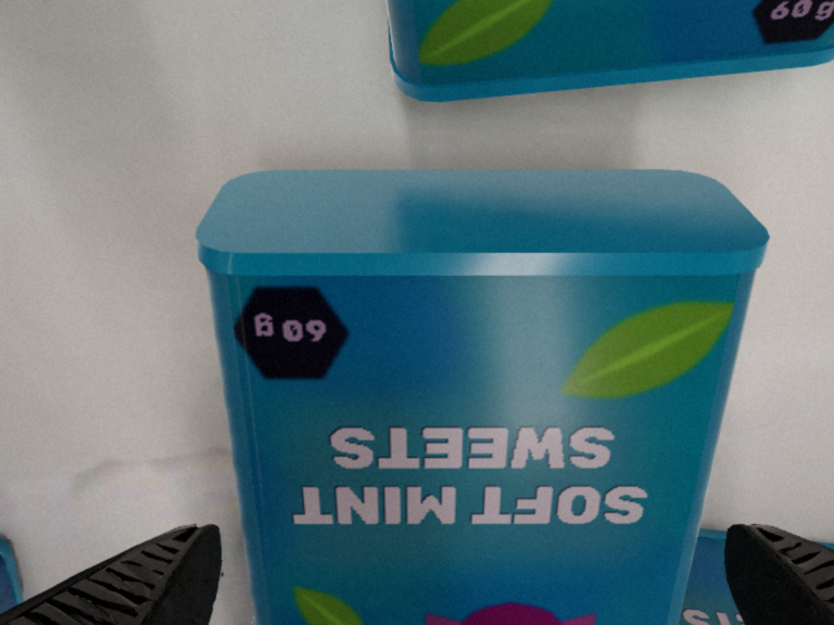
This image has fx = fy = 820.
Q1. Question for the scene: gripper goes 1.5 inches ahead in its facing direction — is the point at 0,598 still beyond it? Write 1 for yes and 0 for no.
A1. 1

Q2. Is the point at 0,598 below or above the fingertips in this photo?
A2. below

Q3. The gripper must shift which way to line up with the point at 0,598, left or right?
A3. left

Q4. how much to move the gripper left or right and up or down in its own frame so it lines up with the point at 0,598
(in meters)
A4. 0.132 meters to the left and 0.081 meters down

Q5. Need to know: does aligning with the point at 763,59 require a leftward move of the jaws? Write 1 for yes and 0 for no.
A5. 0

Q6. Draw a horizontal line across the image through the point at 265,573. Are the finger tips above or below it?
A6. above

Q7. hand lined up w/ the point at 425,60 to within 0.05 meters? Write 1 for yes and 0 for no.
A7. 0

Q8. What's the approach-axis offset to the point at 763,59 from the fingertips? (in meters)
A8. 0.024 meters

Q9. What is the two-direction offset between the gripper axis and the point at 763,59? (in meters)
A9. 0.052 meters to the right and 0.075 meters up

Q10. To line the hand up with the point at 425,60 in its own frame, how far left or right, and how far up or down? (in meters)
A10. 0.008 meters to the left and 0.075 meters up

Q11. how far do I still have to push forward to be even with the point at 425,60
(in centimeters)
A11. 2.1 centimeters

